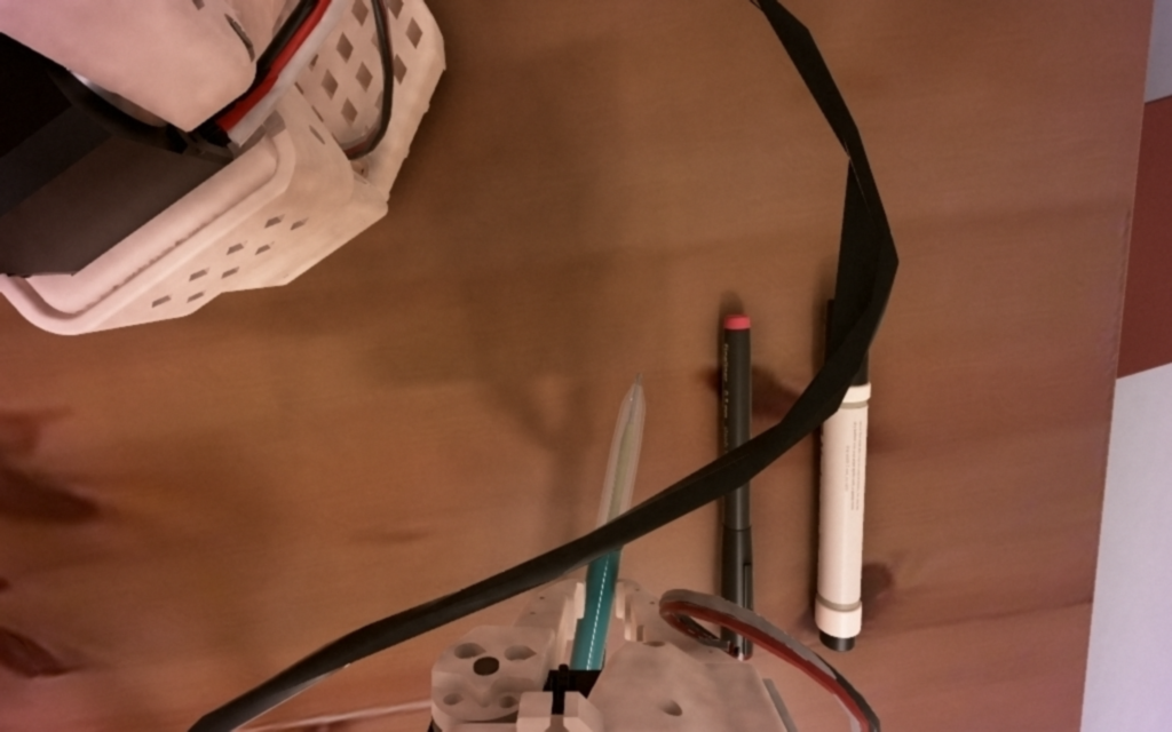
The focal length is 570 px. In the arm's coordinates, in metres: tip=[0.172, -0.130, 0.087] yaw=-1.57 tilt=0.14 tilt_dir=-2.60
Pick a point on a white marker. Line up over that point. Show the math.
White marker: pixel (846, 623)
Going straight down, the gripper lands at: (563, 533)
Error right in the image ≈ 0.110 m
Error up in the image ≈ -0.034 m
Image right, in the arm's axes = (cos(yaw), sin(yaw)) = (cos(-1.57), sin(-1.57)) = (0.001, -1.000)
Image up, in the arm's axes = (-sin(yaw), cos(yaw)) = (1.000, 0.001)
Move = error right × image right + error up × image up = 0.110 × (0.001, -1.000) + (-0.034) × (1.000, 0.001) = (-0.034, -0.110) m
Goal = tip + move = (0.172, -0.130) + (-0.034, -0.110) = (0.138, -0.240) m
Distance to move = √((-0.034)² + (-0.110)²) = 0.115 m
Lined up before moving (within 0.02 m)? 0.115 ≥ 0.02, so no
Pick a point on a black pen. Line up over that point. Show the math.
Black pen: pixel (735, 333)
Going straight down, the gripper lands at: (563, 533)
Error right in the image ≈ 0.062 m
Error up in the image ≈ 0.080 m
Image right, in the arm's axes = (cos(yaw), sin(yaw)) = (cos(-1.57), sin(-1.57)) = (0.001, -1.000)
Image up, in the arm's axes = (-sin(yaw), cos(yaw)) = (1.000, 0.001)
Move = error right × image right + error up × image up = 0.062 × (0.001, -1.000) + 0.080 × (1.000, 0.001) = (0.080, -0.062) m
Goal = tip + move = (0.172, -0.130) + (0.080, -0.062) = (0.252, -0.192) m
Distance to move = √(0.080² + (-0.062)²) = 0.101 m
Lined up before moving (within 0.02 m)? 0.101 ≥ 0.02, so no
